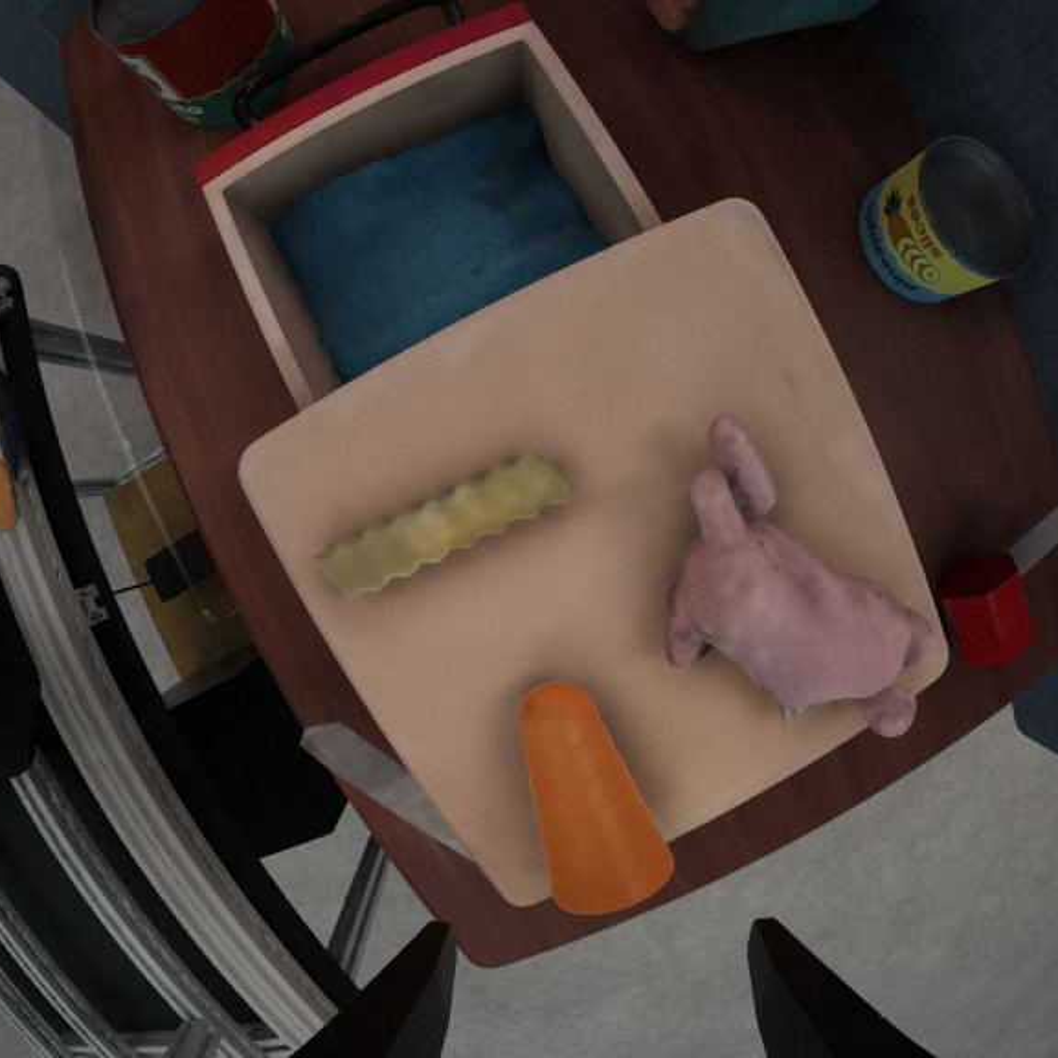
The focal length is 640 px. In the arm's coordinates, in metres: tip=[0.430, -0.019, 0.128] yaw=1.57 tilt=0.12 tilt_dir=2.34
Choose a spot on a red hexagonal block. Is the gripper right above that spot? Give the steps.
Red hexagonal block: at (974, 583)
Going straight down, the gripper lands at: (587, 852)
Gap right in the image ≈ 0.186 m
Gap up in the image ≈ 0.038 m
Image right, in the arm's axes = (cos(yaw), sin(yaw)) = (cos(1.57), sin(1.57)) = (0.001, 1.000)
Image up, in the arm's axes = (-sin(yaw), cos(yaw)) = (-1.000, 0.001)
Move = gap right × image right + gap up × image up = 0.186 × (0.001, 1.000) + 0.038 × (-1.000, 0.001) = (-0.038, 0.186) m
Target = tip + move = (0.430, -0.019) + (-0.038, 0.186) = (0.392, 0.167) m
Distance to move = √((-0.038)² + 0.186²) = 0.190 m
Lined up (within 0.02 m)? 0.190 ≥ 0.02, so no
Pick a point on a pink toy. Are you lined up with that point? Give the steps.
Pink toy: at (814, 618)
Going straight down, the gripper lands at: (587, 852)
Gap right in the image ≈ 0.048 m
Gap up in the image ≈ 0.056 m
Image right, in the arm's axes = (cos(yaw), sin(yaw)) = (cos(1.57), sin(1.57)) = (0.001, 1.000)
Image up, in the arm's axes = (-sin(yaw), cos(yaw)) = (-1.000, 0.001)
Move = gap right × image right + gap up × image up = 0.048 × (0.001, 1.000) + 0.056 × (-1.000, 0.001) = (-0.056, 0.048) m
Target = tip + move = (0.430, -0.019) + (-0.056, 0.048) = (0.374, 0.029) m
Distance to move = √((-0.056)² + 0.048²) = 0.074 m
Lined up (within 0.02 m)? 0.074 ≥ 0.02, so no
